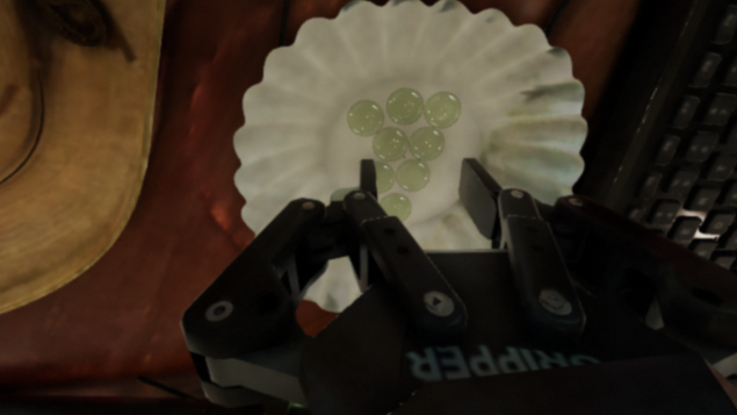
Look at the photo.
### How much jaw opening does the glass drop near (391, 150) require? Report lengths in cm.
1.9

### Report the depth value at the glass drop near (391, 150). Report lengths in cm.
17.6

